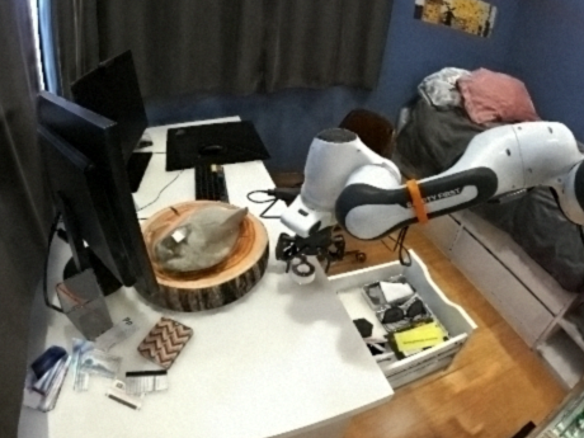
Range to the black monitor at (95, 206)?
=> 50.1 cm
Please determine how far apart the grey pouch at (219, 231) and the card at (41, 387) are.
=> 51.6 cm
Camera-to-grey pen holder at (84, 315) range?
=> 58.1 cm
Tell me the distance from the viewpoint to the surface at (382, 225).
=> 50.7 cm
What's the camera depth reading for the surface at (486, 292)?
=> 171.1 cm
